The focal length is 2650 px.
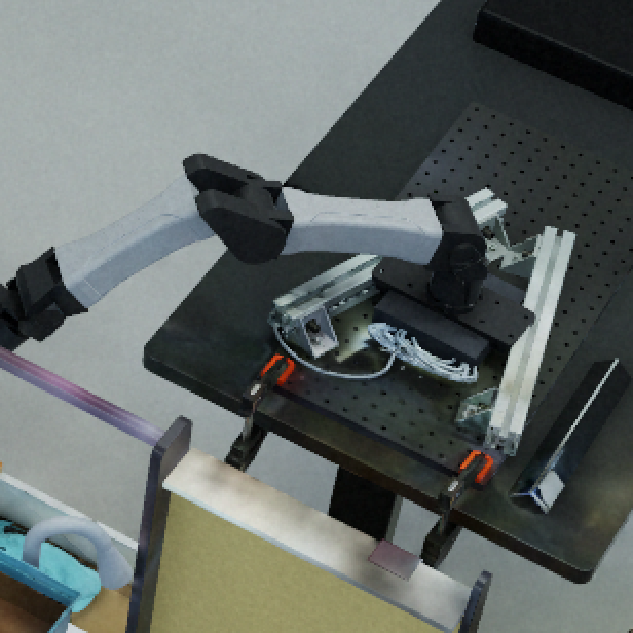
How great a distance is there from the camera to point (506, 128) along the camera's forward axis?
11.640 feet

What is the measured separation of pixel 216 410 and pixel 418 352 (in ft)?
3.093

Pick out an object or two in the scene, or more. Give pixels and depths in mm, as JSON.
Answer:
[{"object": "angle bar", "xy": [605, 393], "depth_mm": 3226}, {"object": "gray faucet spout", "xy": [58, 525], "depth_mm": 2885}]

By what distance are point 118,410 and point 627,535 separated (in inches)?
62.33

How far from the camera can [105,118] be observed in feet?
14.855

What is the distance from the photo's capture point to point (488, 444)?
314.2cm

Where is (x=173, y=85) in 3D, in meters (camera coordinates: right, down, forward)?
(-0.247, -0.399, 4.611)

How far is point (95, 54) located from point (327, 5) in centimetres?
45.5

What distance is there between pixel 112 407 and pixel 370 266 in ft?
2.339

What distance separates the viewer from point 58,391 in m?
2.641

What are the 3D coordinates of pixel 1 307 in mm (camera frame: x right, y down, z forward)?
(-360, -11, 3023)

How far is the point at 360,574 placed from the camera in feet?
8.425

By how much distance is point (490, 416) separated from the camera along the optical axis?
3135mm

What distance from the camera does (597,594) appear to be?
3953 mm

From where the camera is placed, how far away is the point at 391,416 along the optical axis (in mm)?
3162
